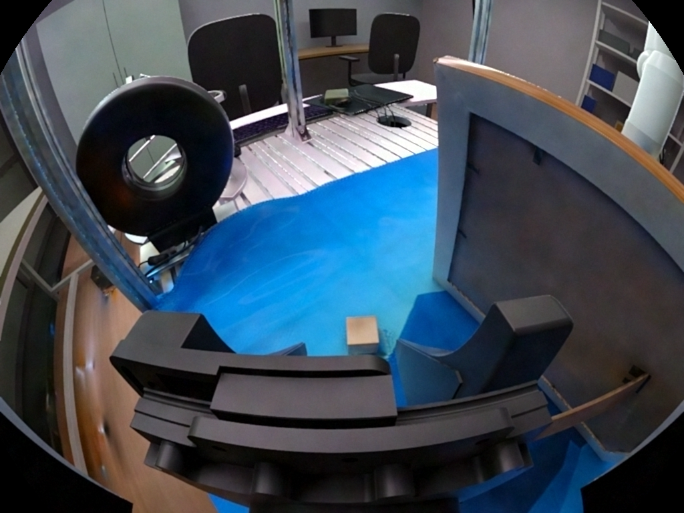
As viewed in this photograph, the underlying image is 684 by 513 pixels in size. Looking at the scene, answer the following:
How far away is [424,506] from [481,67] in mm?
168

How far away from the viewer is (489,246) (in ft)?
0.607

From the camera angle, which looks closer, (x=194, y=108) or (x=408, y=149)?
(x=194, y=108)

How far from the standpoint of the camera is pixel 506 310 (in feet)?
0.158

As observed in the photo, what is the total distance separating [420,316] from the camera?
0.956 feet

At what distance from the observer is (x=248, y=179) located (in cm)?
49.2

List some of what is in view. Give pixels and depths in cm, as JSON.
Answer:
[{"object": "olive-green block", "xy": [338, 99], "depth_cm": 72.2}, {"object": "small wooden cube", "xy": [357, 343], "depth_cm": 24.3}]

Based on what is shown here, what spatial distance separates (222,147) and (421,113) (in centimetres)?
84.7

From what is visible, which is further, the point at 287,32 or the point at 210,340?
the point at 287,32

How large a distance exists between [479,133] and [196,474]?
178 mm

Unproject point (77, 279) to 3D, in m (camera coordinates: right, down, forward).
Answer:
(-1.737, 0.151, 1.129)

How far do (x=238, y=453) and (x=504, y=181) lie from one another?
0.167 m

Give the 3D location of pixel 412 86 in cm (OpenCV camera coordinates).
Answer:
(32.0, -77.2, 101.4)

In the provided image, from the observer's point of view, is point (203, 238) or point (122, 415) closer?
point (203, 238)

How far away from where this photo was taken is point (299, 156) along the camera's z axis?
1.772 ft

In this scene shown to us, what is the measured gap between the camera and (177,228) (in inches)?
13.90

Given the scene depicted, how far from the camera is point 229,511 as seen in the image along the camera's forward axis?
0.154m

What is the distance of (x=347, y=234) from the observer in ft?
1.250
